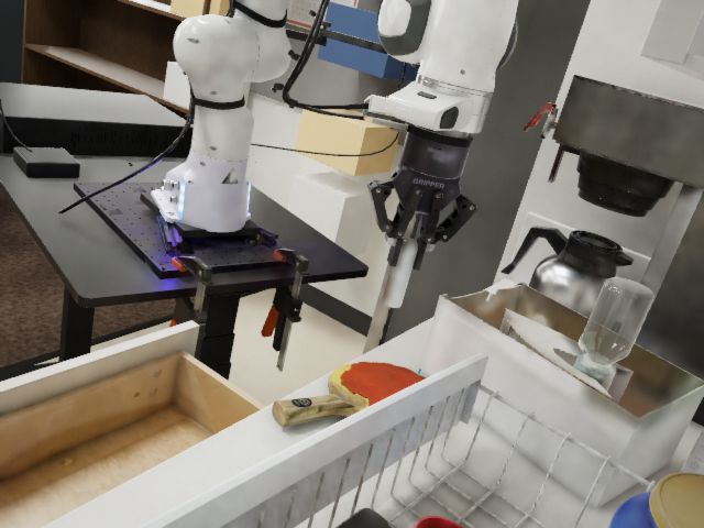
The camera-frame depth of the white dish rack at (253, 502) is 480 mm.
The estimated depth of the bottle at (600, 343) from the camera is 777 mm.
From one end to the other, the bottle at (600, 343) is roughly 128 mm.
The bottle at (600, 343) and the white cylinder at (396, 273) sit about 258 mm from each other.
